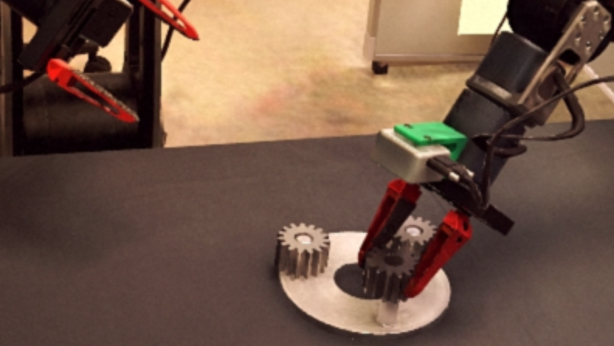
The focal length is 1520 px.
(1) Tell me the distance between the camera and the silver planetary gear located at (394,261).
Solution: ~1.14 m
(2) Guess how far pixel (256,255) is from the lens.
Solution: ~1.23 m
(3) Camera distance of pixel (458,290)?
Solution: ~1.22 m
